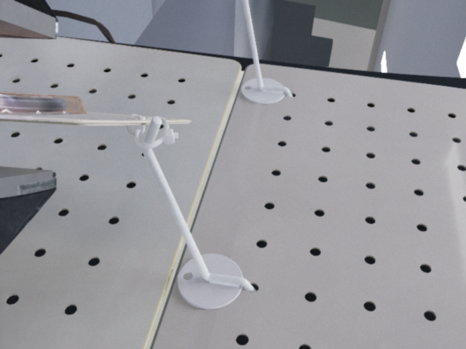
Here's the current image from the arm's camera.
<question>Which one's closer to my fingers, the point at [3, 144] or the point at [23, 325]?</question>
<answer>The point at [23, 325]</answer>
<question>What is the fingertip distance to the point at [102, 259]?</question>
<answer>Approximately 4.9 in</answer>
